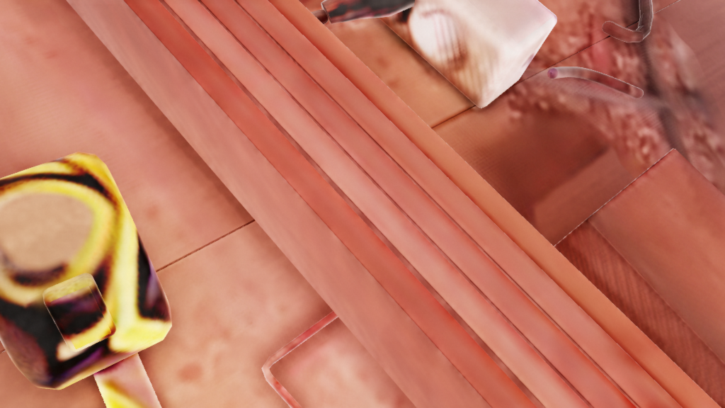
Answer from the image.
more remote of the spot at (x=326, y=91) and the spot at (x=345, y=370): the spot at (x=345, y=370)
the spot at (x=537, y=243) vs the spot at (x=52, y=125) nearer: the spot at (x=537, y=243)
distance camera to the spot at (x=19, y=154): 274 mm
